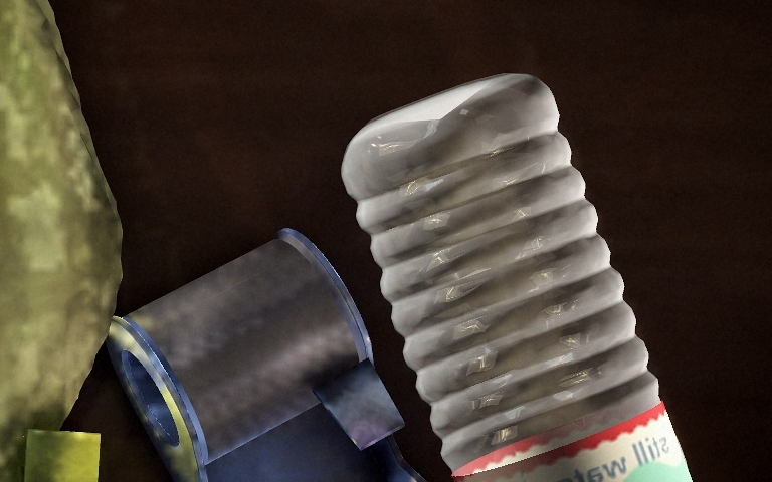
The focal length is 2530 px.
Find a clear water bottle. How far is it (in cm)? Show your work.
Pixel: (472, 283)
Edges: (405, 343), (615, 269)
Size in the image = sqrt((615 - 405)**2 + (343 - 269)**2) = 223 px
True size ~ 6.0 cm
Distance from the camera = focal length * true size / size in the image = 2530 * 6.0 / 223 = 68.1 cm
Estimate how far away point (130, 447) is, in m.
0.694
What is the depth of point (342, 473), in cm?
70.9
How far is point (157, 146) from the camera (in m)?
0.708
